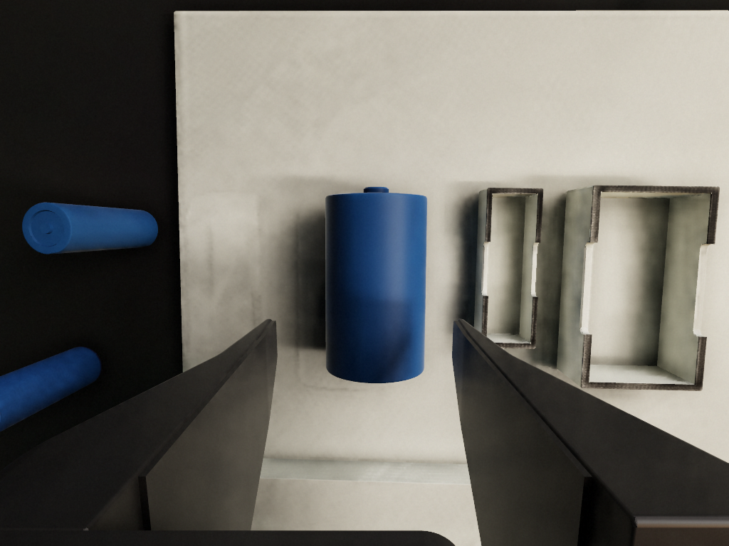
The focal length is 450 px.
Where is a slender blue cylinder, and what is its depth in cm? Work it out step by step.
Pixel: (98, 225)
Edges: (90, 206), (90, 250)
Size in the image = 250 - 206 = 44 px
Physical size ~ 1.4 cm
Depth = focal length * physical size / size in the image = 450 * 1.4 / 44 = 14.3 cm
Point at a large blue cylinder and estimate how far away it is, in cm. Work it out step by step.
Pixel: (360, 348)
Edges: (376, 187), (376, 383)
Size in the image = 383 - 187 = 196 px
Physical size ~ 5.9 cm
Depth = focal length * physical size / size in the image = 450 * 5.9 / 196 = 13.5 cm
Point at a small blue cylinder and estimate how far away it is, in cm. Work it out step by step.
Pixel: (64, 370)
Edges: (33, 363), (54, 402)
Size in the image = sqrt((54 - 33)**2 + (402 - 363)**2) = 44 px
Physical size ~ 1.6 cm
Depth = focal length * physical size / size in the image = 450 * 1.6 / 44 = 16.4 cm
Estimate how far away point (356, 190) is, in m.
0.166
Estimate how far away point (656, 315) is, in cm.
16.7
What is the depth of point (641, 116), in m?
0.160
